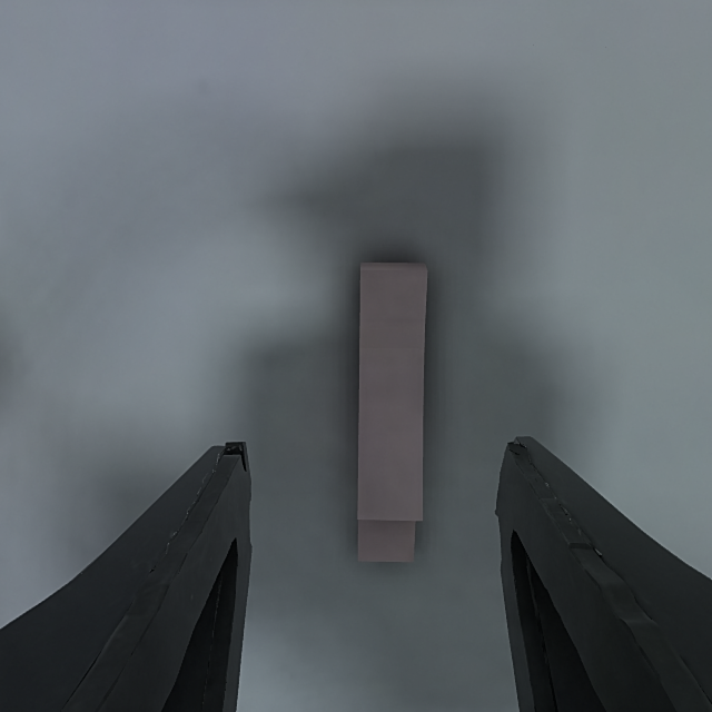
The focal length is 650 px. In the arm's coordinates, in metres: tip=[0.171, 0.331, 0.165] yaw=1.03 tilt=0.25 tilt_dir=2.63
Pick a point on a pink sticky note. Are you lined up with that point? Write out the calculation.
Pink sticky note: at (389, 309)
Spot straight below the gripper: (371, 292)
Gap right in the picture ≈ 0.004 m
Gap up in the picture ≈ -0.005 m
Picture right, in the arm's axes = (cos(yaw), sin(yaw)) = (cos(1.03), sin(1.03)) = (0.515, 0.857)
Picture up, in the arm's axes = (-sin(yaw), cos(yaw)) = (-0.857, 0.515)
Move = gap right * picture right + gap up * picture up = 0.004 * (0.515, 0.857) + (-0.005) * (-0.857, 0.515) = (0.006, 0.001) m
New position = tip + move = (0.171, 0.331) + (0.006, 0.001) = (0.177, 0.332) m
Distance to move = sqrt(0.006^2 + 0.001^2) = 0.006 m
Lined up (within 0.02 m)? 0.006 < 0.02, so yes
